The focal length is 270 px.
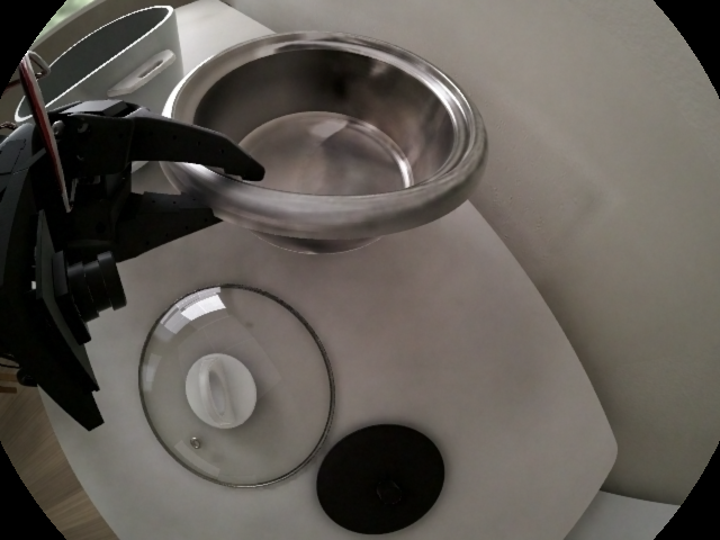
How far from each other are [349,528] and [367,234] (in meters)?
0.26

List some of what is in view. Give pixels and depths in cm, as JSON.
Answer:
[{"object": "glass lid", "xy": [191, 377], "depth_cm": 18.7}, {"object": "steel pot", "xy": [396, 160], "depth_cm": 25.7}]

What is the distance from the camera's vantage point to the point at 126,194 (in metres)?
0.09

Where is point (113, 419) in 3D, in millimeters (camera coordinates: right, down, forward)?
(-253, 153, 170)

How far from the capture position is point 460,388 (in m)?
0.24

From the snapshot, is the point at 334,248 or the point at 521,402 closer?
the point at 334,248

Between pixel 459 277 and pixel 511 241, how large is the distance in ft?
0.45

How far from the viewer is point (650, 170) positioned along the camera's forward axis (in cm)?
13.9

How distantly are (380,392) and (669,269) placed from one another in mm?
337

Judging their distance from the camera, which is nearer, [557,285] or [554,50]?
[554,50]

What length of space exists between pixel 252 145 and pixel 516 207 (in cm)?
32.3

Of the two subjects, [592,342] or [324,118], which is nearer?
[324,118]

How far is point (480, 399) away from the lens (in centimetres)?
24.4

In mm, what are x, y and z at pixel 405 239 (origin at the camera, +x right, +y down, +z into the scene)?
(48, -33, 288)

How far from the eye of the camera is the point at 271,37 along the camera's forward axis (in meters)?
0.17

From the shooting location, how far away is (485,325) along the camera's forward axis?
0.890ft

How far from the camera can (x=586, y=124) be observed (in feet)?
0.58

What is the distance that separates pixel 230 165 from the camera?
0.10m
